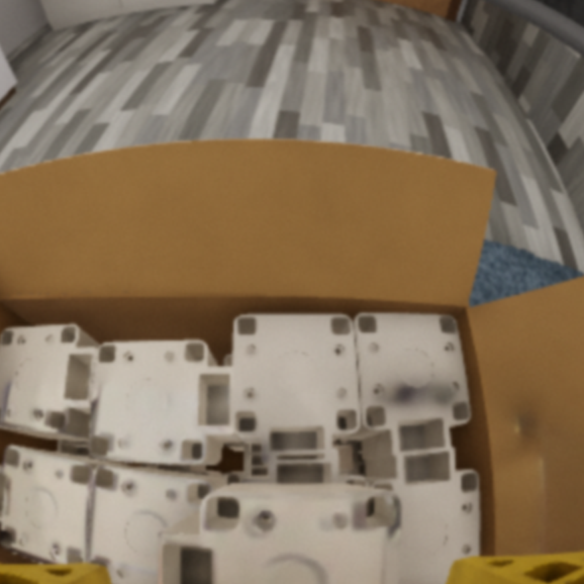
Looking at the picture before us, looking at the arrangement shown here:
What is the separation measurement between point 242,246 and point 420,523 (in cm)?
15.5

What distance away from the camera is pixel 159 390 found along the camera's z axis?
158mm

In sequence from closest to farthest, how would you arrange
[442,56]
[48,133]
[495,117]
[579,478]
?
1. [579,478]
2. [48,133]
3. [495,117]
4. [442,56]

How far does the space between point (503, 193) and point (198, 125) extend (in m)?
0.79

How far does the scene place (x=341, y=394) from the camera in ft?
0.54

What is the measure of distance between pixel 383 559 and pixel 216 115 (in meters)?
0.97

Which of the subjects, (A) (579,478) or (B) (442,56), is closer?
(A) (579,478)

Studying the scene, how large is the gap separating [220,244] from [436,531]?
0.561 ft

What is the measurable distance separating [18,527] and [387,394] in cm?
20.6

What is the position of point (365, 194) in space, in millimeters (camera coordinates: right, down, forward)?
(31, -42, 147)

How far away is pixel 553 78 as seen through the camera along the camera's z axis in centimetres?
86.6

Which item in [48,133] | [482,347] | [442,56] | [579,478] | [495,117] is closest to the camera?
[579,478]

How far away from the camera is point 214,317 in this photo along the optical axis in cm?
19.3

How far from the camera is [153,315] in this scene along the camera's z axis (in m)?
0.19

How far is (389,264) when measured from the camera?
16.5cm

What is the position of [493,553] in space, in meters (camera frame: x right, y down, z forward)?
(0.102, 0.119, 0.118)

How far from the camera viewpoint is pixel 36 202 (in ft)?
0.45

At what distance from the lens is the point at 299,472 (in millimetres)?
165

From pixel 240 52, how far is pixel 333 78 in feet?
1.17

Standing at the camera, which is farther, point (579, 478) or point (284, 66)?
point (284, 66)

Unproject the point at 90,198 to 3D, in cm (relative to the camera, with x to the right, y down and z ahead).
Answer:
(-9.0, -4.6, 14.1)

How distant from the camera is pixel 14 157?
794 millimetres

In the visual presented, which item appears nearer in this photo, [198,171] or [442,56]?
[198,171]
